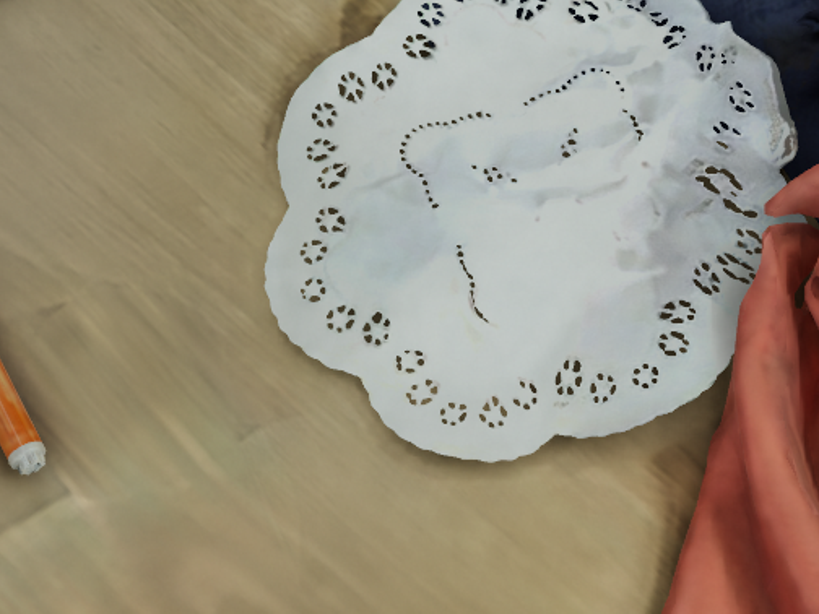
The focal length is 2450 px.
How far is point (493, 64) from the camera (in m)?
1.07
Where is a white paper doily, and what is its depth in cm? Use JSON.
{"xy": [576, 229], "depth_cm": 102.0}
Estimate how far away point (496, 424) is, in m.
1.00
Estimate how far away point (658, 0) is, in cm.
105.6
